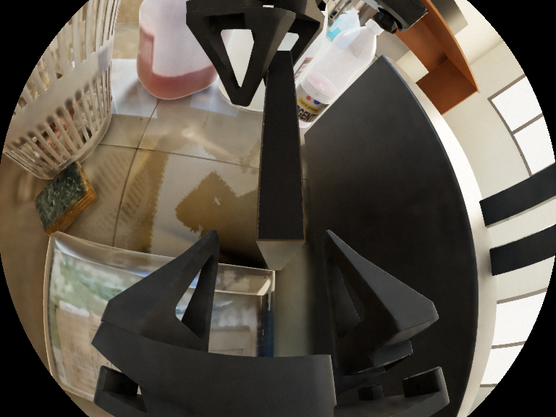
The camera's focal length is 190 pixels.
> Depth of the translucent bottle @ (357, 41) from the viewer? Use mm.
Approximately 207 millimeters.
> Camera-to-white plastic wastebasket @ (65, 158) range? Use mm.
Approximately 169 millimeters.
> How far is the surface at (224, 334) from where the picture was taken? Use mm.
Approximately 187 millimeters.
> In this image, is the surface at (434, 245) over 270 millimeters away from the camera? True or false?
False.
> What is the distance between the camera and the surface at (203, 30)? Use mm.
Approximately 77 millimeters.
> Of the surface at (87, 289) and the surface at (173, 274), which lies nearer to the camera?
The surface at (173, 274).
